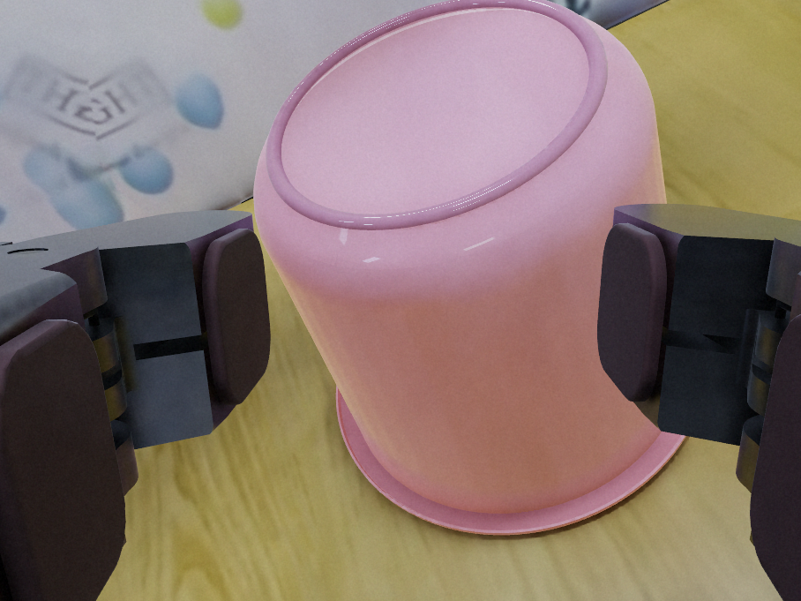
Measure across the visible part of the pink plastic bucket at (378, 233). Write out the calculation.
Physical size ~ 24.3 cm
Opposite edges: (435, 3), (501, 534)
Size in the image = sqrt((501 - 435)**2 + (534 - 3)**2) = 535 px
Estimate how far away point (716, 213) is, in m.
0.129
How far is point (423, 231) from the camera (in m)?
0.220
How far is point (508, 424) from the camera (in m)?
0.280
